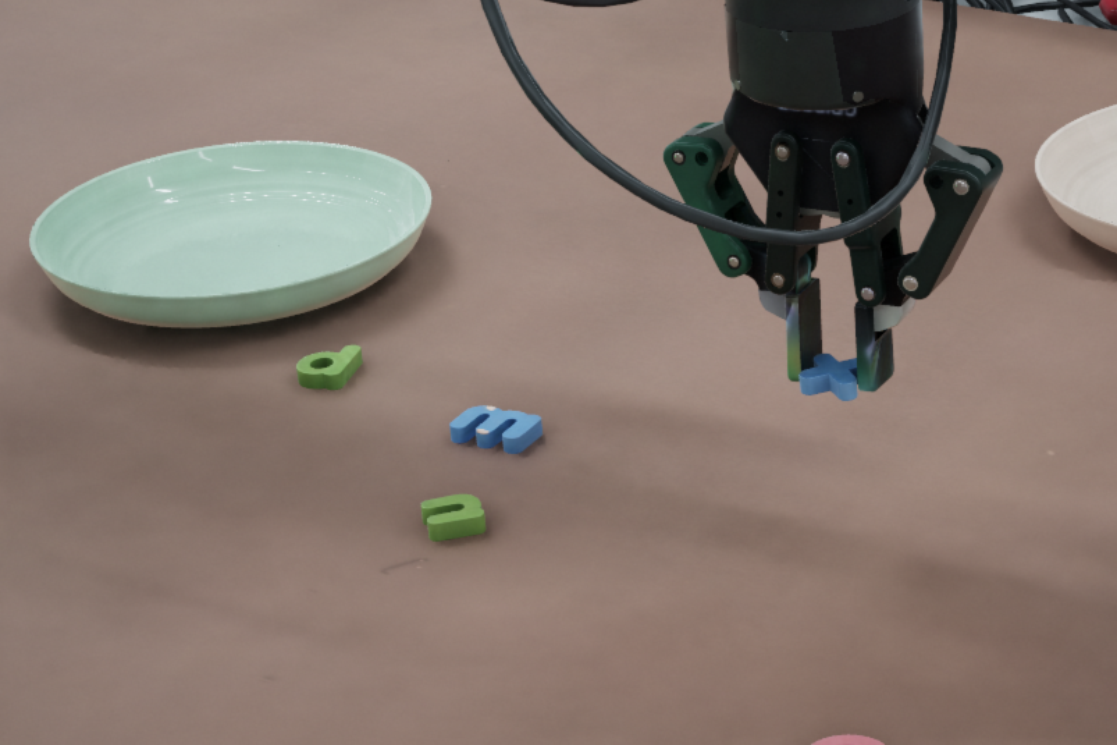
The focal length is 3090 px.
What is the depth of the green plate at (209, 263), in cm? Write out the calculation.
Physical size ≈ 19.6 cm
Edge pixels: (34, 259), (429, 210)
Apparent size = sqrt((429 - 34)^2 + (259 - 210)^2) = 398 px
Distance from the camera = focal length * physical size / apparent size = 3090 * 19.6 / 398 = 152.2 cm
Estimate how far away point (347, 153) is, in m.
1.61
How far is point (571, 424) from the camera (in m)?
1.37
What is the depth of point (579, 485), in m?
1.32
